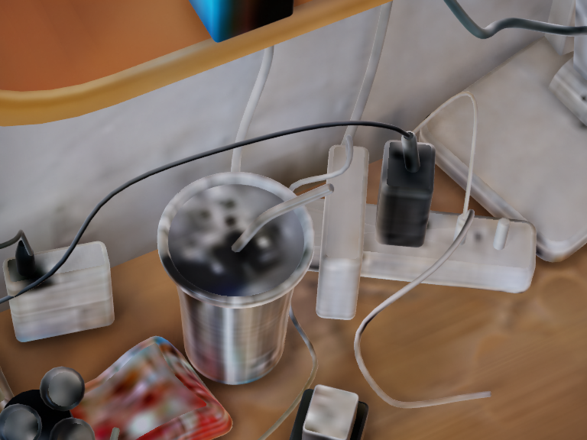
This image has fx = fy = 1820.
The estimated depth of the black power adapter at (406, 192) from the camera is 42.9 in.
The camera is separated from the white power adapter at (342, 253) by 41.6 in.
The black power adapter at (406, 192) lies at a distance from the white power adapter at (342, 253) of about 2.5 in.
